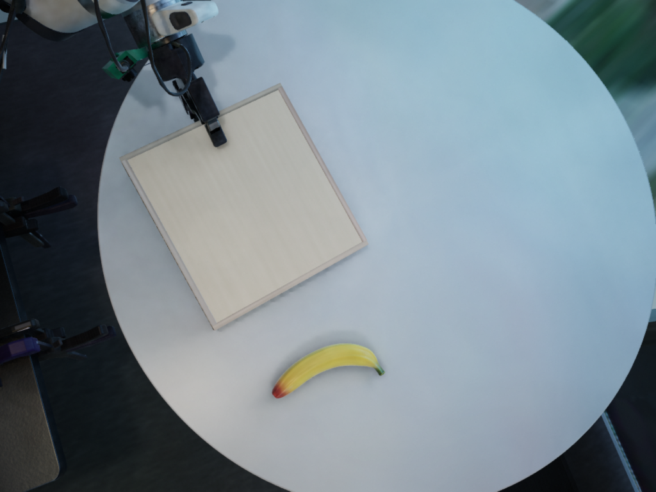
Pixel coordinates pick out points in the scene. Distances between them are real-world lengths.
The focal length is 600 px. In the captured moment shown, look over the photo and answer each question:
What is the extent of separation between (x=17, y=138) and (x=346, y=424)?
134.7 centimetres

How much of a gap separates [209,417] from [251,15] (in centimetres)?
70.9

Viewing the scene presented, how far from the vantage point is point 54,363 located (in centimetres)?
160.9

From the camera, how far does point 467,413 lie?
0.989 m

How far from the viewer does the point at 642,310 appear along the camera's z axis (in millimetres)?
1079

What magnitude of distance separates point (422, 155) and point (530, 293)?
1.017 feet

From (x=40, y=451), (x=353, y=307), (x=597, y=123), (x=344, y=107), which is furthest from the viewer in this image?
(x=597, y=123)

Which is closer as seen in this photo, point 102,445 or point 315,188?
point 315,188

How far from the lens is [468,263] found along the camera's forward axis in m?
1.048

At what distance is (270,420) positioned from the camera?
940 mm

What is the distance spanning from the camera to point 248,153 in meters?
0.947

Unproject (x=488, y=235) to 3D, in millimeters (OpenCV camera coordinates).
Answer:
(286, -19, 1066)

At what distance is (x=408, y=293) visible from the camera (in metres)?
1.020

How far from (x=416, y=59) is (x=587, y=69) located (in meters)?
0.348

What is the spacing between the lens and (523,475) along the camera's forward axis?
98.0 centimetres

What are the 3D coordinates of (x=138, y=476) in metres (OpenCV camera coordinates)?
(-0.500, 0.611, 1.579)

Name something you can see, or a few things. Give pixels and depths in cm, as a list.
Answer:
- yellow banana (318, 359): 93.7 cm
- wooden tray (237, 217): 93.2 cm

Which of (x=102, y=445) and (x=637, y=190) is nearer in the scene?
(x=637, y=190)
